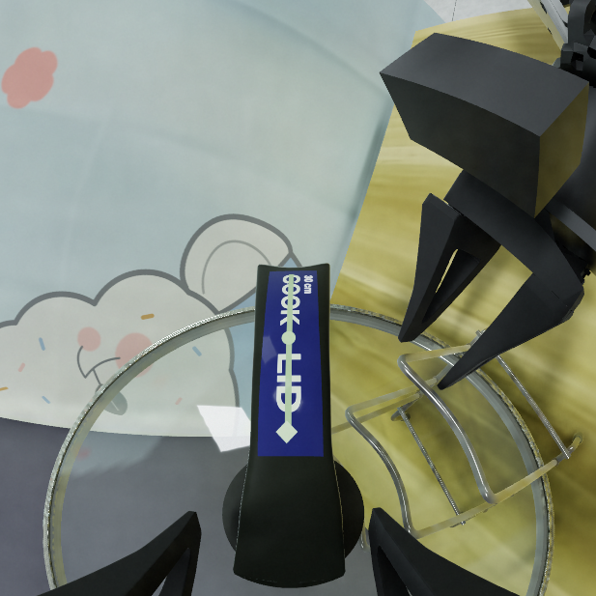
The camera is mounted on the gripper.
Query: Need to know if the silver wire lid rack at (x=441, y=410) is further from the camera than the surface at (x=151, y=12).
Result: no
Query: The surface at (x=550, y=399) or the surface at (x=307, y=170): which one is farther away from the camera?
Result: the surface at (x=307, y=170)
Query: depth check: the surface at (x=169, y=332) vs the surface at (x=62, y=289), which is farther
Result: the surface at (x=169, y=332)
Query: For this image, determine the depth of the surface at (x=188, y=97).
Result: 25.0 centimeters
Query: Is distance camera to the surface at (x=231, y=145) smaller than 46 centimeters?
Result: yes
